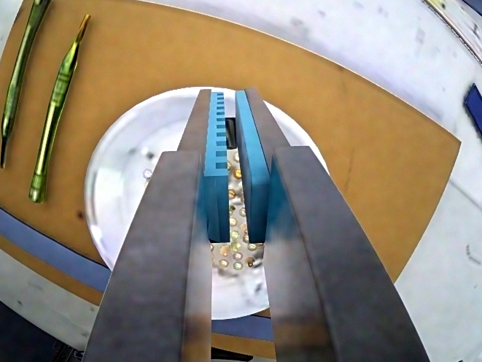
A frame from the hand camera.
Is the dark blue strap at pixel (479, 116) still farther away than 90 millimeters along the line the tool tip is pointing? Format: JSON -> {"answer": false}
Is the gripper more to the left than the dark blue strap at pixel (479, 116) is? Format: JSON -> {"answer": true}
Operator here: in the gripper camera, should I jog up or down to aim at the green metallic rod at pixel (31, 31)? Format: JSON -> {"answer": "up"}
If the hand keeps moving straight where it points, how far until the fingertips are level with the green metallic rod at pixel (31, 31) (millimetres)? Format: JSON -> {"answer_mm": 42}
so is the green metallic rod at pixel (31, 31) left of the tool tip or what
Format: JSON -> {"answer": true}
